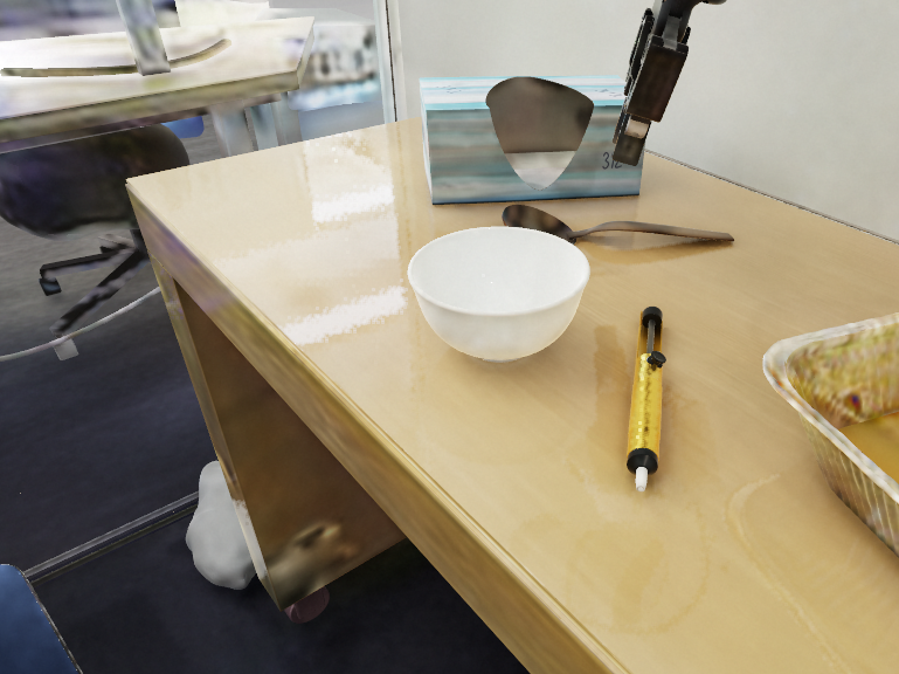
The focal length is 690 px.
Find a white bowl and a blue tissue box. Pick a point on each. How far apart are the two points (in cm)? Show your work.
White bowl: pixel (503, 314), depth: about 43.2 cm
Blue tissue box: pixel (579, 109), depth: about 80.6 cm
Difference in the image plane: about 27.9 cm
Depth difference = 80.6 - 43.2 = 37.4 cm
Straight-line distance = sqrt(difference in the image plane^2 + depth difference^2) = sqrt(27.9^2 + 37.4^2) = 46.7 cm
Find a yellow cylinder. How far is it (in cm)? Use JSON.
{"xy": [641, 427], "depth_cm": 42.1}
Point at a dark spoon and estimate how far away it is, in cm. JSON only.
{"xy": [525, 214], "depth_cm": 65.4}
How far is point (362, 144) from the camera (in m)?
0.868
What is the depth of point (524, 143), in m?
0.818
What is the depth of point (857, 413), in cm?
44.8
